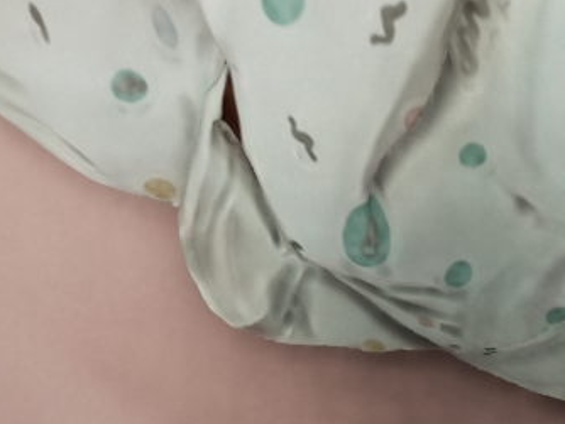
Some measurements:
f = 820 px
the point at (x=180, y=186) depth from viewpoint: 28.6 cm
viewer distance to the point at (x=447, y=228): 25.1 cm
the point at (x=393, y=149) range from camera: 25.2 cm
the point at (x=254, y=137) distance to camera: 25.6 cm
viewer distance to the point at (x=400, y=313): 27.1 cm
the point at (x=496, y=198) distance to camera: 24.8 cm
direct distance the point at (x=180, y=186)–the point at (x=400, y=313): 8.7 cm
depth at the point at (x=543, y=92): 24.1 cm
